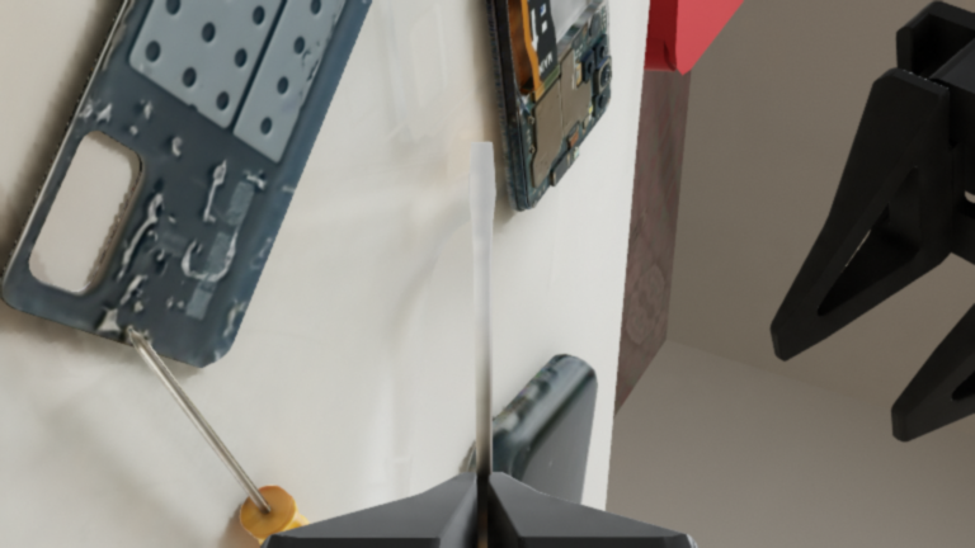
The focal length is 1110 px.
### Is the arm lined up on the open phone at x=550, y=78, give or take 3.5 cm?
No

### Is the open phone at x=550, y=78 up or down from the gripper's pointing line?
Up

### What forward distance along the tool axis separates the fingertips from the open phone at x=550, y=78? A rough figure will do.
~20 cm

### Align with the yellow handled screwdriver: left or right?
Left

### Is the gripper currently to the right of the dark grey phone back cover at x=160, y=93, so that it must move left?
Yes

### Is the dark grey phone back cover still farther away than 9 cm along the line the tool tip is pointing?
No

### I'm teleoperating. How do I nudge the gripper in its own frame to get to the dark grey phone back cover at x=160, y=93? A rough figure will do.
6 cm to the left, 7 cm up, 5 cm forward

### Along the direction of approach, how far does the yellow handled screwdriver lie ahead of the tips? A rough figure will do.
~8 cm

